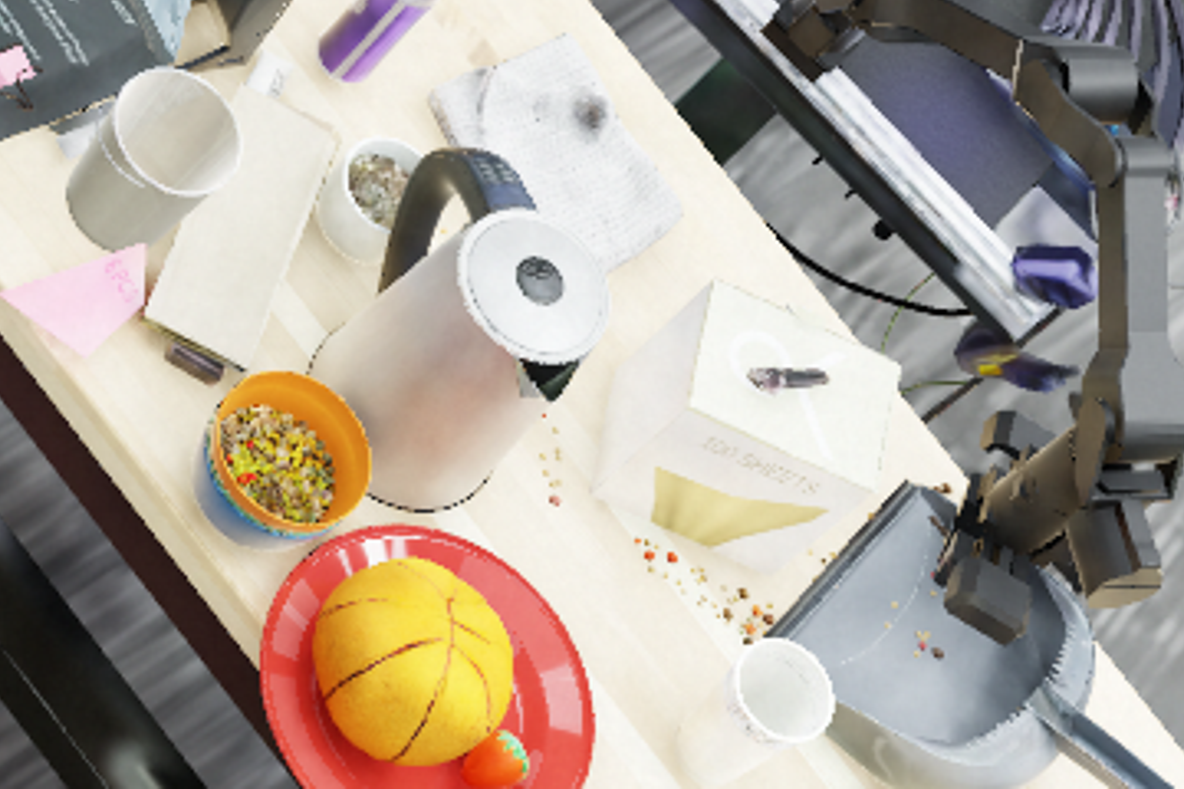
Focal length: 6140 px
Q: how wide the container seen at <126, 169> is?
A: 0.09 m.
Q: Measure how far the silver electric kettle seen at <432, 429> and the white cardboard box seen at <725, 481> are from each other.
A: 0.24 m.
